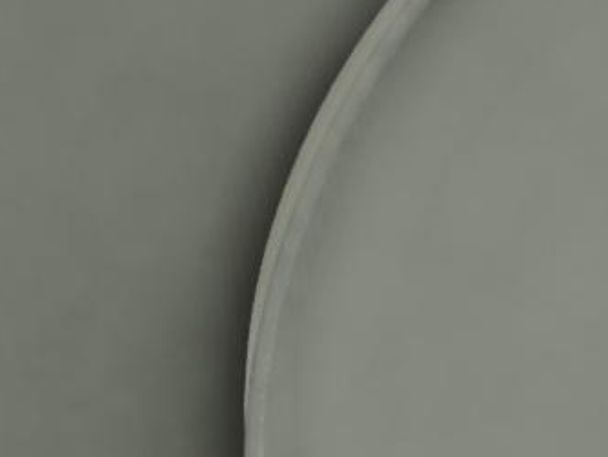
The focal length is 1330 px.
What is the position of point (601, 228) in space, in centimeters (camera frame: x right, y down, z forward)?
(4.7, 0.0, 21.3)

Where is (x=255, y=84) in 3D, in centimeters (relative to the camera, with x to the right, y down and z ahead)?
(-0.7, -2.0, 18.3)

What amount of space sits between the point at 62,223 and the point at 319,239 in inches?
1.48

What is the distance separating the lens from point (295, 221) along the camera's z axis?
6.52 inches

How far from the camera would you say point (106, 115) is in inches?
6.89

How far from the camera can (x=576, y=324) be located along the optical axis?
8.56 inches

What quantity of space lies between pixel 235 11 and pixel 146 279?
39 millimetres

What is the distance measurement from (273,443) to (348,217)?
3.6cm

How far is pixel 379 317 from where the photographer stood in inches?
7.90

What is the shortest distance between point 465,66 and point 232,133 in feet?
0.12

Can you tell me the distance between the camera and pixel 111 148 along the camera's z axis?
177 millimetres

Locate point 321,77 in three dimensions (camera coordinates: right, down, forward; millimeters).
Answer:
(2, -21, 187)

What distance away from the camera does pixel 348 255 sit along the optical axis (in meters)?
0.19

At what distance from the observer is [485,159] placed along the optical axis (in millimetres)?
199

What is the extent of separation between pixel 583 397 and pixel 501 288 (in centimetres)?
2.9

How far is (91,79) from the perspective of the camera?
6.79 inches

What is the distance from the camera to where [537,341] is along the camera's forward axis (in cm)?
21.5
